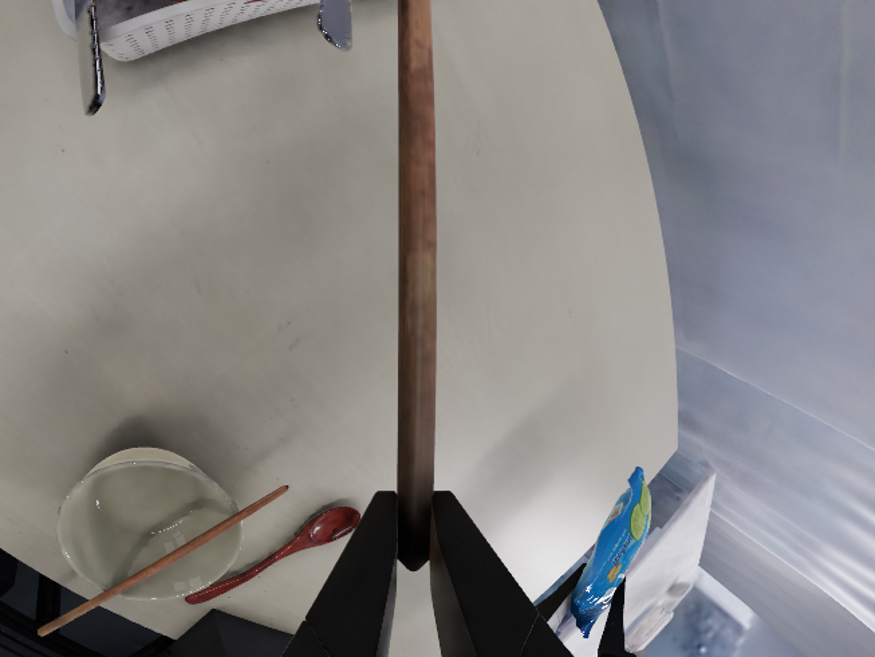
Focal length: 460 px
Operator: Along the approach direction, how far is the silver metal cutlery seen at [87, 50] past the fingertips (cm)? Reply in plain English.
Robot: 7.9 centimetres forward.
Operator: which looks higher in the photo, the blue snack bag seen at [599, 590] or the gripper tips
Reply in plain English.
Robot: The gripper tips are higher in the photo.
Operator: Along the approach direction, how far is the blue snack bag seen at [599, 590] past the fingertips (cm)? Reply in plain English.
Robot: 9.4 centimetres forward.
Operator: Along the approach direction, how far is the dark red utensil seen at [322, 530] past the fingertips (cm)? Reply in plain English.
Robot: 19.6 centimetres forward.
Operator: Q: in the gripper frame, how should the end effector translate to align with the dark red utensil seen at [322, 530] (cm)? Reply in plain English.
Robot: Jog 6.3 centimetres left and 25.2 centimetres down.
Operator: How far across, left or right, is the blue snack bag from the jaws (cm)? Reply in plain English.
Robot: Should be 14.7 centimetres right.
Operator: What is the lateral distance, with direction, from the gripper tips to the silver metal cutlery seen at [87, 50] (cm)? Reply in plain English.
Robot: Roughly 10.4 centimetres left for the silver metal cutlery seen at [87, 50].
